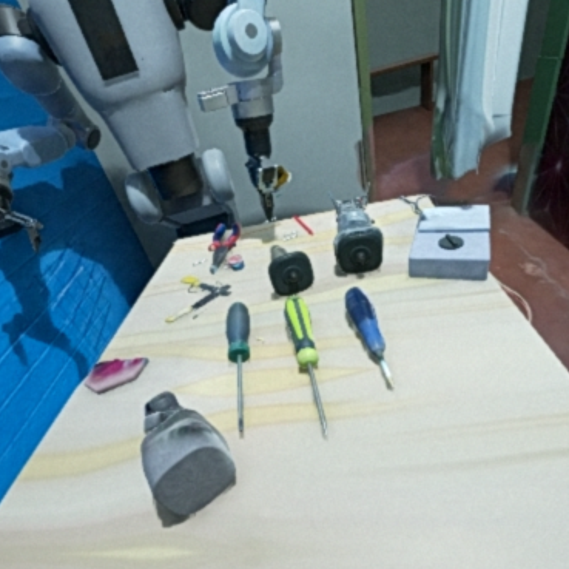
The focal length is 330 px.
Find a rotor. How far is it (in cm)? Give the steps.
Location: (289, 281)
Endpoints: (268, 270), (312, 270)
Size in pixels = 312 - 268 = 44 px
True size: about 7.2 cm
Depth = focal length * true size / size in pixels = 330 * 7.2 / 44 = 54.0 cm
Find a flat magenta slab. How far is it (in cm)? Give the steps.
Location: (101, 384)
Endpoints: (83, 385), (147, 359)
Size in pixels = sqrt((147 - 83)^2 + (385 - 359)^2) = 69 px
True size: about 9.7 cm
Depth = focal length * true size / size in pixels = 330 * 9.7 / 69 = 46.4 cm
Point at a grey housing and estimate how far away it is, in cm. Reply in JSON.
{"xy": [191, 461], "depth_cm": 29.0}
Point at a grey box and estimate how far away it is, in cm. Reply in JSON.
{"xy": [458, 255], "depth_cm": 46.7}
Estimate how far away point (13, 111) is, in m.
1.001
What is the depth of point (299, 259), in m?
0.526
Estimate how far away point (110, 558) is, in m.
0.302
